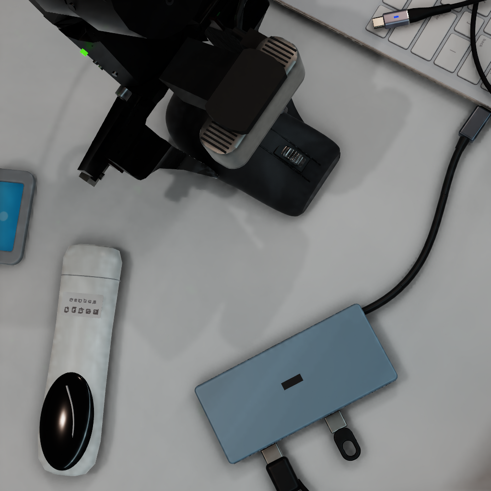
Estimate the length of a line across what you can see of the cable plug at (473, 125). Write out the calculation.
Physical size ≈ 3.2 cm
Edge pixels: (458, 148), (485, 109)
Size in pixels = √((485 − 458)² + (148 − 109)²) = 47 px
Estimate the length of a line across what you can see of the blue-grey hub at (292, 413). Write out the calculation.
Physical size ≈ 12.4 cm
Edge pixels: (223, 450), (391, 362)
Size in pixels = √((391 − 223)² + (450 − 362)²) = 190 px
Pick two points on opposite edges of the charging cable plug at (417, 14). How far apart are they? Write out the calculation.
Physical size ≈ 5.4 cm
Edge pixels: (373, 24), (450, 7)
Size in pixels = √((450 − 373)² + (24 − 7)²) = 79 px
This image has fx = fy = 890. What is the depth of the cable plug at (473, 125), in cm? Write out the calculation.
Distance from the camera = focal length × physical size / size in pixels = 890 × 3.2 / 47 = 60.6 cm
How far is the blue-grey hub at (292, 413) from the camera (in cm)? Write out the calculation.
Distance from the camera = focal length × physical size / size in pixels = 890 × 12.4 / 190 = 58.1 cm
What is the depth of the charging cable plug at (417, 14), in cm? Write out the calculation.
Distance from the camera = focal length × physical size / size in pixels = 890 × 5.4 / 79 = 60.8 cm
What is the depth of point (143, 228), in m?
0.634
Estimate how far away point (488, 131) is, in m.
0.613
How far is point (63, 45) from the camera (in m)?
0.668
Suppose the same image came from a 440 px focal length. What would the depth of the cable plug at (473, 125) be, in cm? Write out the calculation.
Distance from the camera = focal length × physical size / size in pixels = 440 × 3.2 / 47 = 30.0 cm
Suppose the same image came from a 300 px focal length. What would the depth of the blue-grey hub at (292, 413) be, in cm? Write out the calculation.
Distance from the camera = focal length × physical size / size in pixels = 300 × 12.4 / 190 = 19.6 cm
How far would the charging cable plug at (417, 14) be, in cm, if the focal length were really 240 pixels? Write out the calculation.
Distance from the camera = focal length × physical size / size in pixels = 240 × 5.4 / 79 = 16.4 cm
